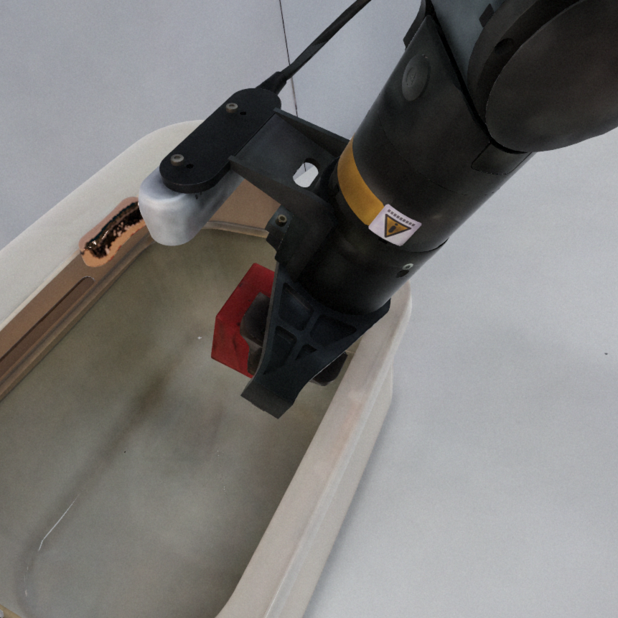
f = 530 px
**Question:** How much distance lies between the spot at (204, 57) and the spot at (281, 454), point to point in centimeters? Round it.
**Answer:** approximately 42 centimeters

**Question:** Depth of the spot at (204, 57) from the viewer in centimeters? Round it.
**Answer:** approximately 57 centimeters

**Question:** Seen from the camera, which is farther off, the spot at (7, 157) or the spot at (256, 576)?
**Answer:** the spot at (7, 157)

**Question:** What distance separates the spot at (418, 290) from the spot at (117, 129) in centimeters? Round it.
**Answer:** approximately 35 centimeters

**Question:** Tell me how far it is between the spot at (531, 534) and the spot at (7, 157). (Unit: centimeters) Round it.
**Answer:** approximately 52 centimeters

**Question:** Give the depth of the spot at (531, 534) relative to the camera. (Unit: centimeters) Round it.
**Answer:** approximately 38 centimeters

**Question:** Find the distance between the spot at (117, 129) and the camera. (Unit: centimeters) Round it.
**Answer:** approximately 53 centimeters

